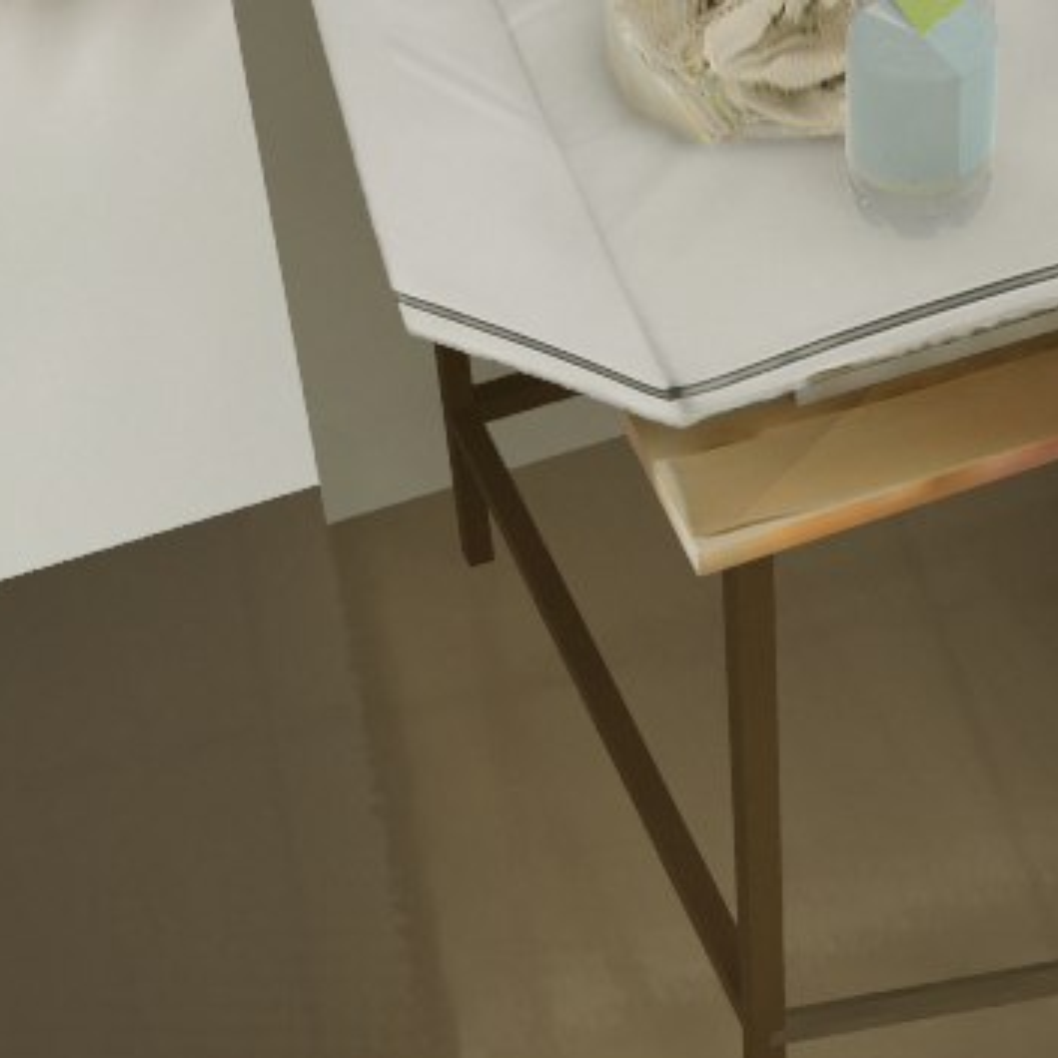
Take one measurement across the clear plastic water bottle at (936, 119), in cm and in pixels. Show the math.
Real size ~ 8.0 cm
Edge pixels: (845, 119), (995, 119)
Size in the image = 995 - 845 = 150 px
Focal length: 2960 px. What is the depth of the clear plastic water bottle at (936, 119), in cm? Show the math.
Depth = focal length * real size / size in the image = 2960 * 8.0 / 150 = 157.9 cm
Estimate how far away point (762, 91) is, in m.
1.734
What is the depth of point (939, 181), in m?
1.615
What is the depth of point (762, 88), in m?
1.733
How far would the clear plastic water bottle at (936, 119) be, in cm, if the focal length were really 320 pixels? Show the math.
Depth = focal length * real size / size in the image = 320 * 8.0 / 150 = 17.1 cm
